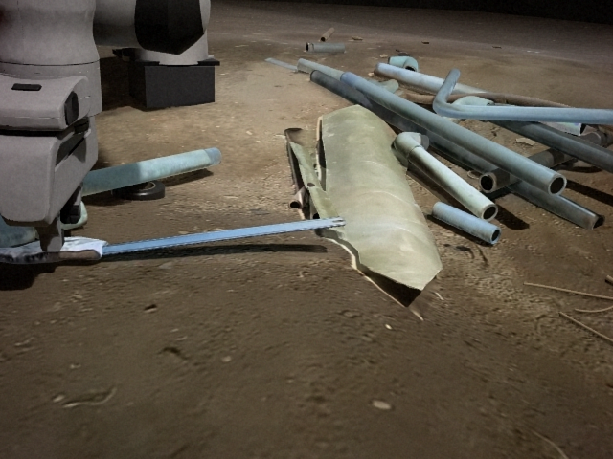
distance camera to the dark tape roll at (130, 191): 80.0 centimeters
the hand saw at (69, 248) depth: 59.5 centimeters
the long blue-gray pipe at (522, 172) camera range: 81.0 centimeters
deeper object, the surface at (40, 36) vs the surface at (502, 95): the surface at (502, 95)
